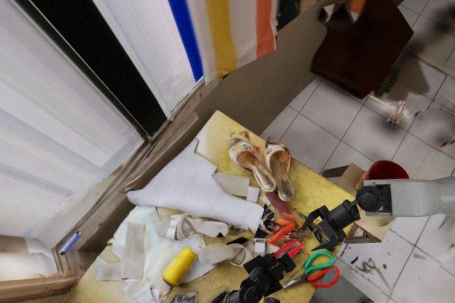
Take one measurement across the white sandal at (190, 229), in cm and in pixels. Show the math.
Physical span ≈ 9.0 cm
Edges: (189, 213), (191, 238)
Apparent span = √((191 − 189)² + (238 − 213)²) = 25 px
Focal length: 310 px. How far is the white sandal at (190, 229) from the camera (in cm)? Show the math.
Depth = focal length × physical span / apparent span = 310 × 9.0 / 25 = 111.6 cm
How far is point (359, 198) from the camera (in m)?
0.783
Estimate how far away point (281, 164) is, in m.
1.186
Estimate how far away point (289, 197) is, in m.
1.080
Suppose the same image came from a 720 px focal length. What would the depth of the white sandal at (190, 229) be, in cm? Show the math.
Depth = focal length × physical span / apparent span = 720 × 9.0 / 25 = 259.2 cm
